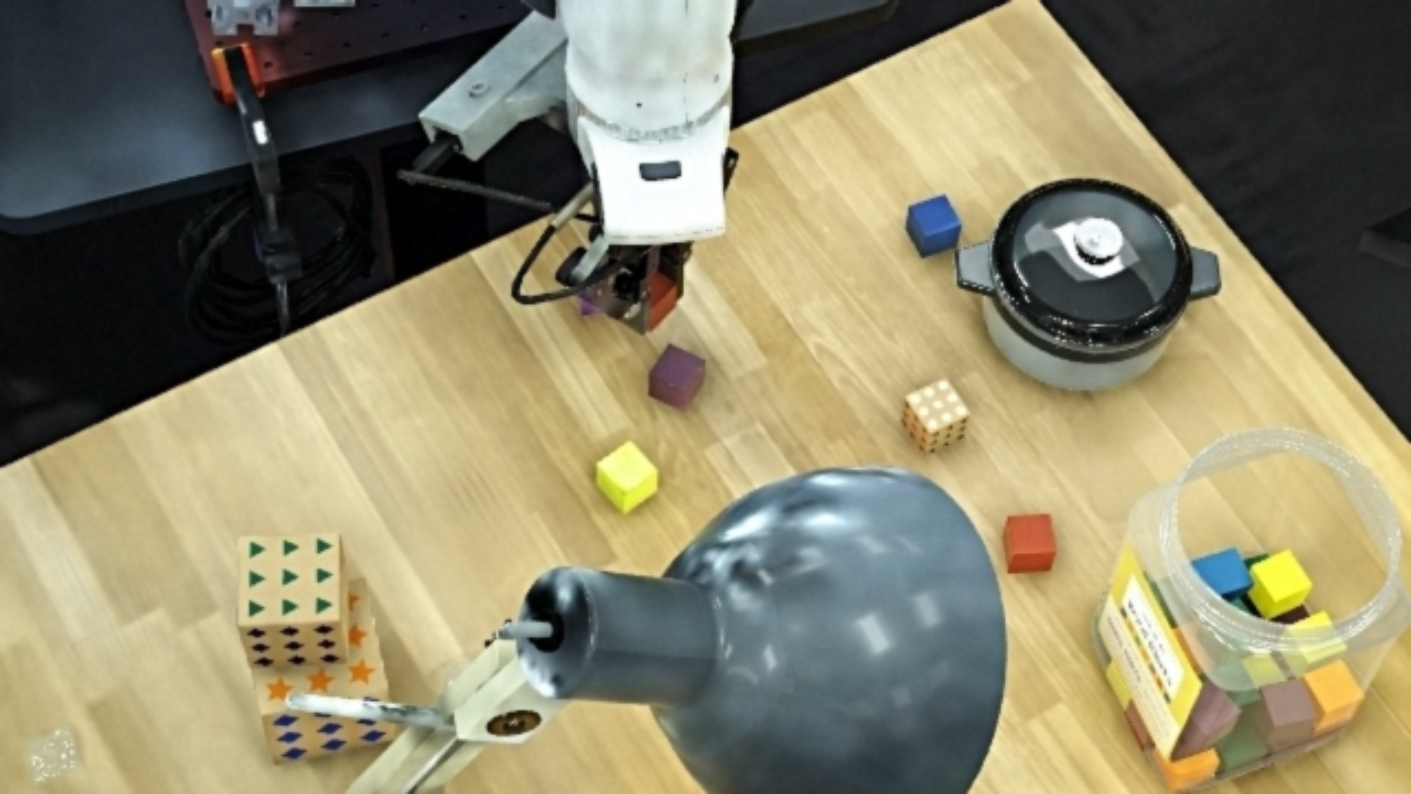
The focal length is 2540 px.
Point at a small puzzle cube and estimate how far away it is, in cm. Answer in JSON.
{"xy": [922, 415], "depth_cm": 151.1}
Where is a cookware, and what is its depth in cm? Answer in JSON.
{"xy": [1105, 254], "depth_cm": 150.6}
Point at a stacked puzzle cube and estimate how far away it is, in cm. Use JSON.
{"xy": [274, 598], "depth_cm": 133.1}
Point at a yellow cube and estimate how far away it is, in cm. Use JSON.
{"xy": [633, 486], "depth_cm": 148.4}
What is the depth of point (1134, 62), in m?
2.64
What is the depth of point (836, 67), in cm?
261.9
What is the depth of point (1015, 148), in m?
1.65
